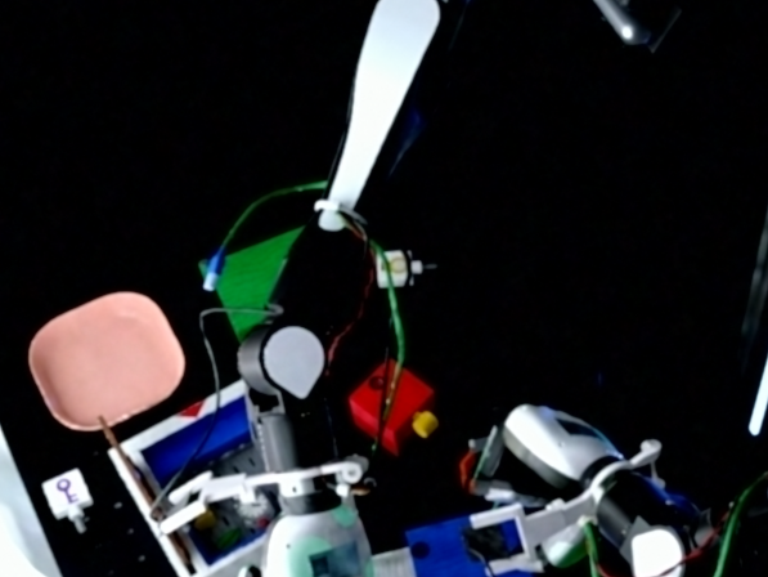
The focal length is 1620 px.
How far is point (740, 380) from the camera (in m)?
2.11
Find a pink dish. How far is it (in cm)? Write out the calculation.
Position in the image: (108, 371)
Edge pixels: (42, 391), (171, 331)
Apparent size = sqrt((171 - 42)**2 + (391 - 331)**2) = 142 px
Physical size ~ 13.2 cm
Depth = focal length * physical size / apparent size = 1620 * 13.2 / 142 = 150.6 cm
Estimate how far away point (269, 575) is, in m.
1.27
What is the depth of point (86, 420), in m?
1.54
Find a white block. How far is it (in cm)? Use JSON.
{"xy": [75, 495], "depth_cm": 149.1}
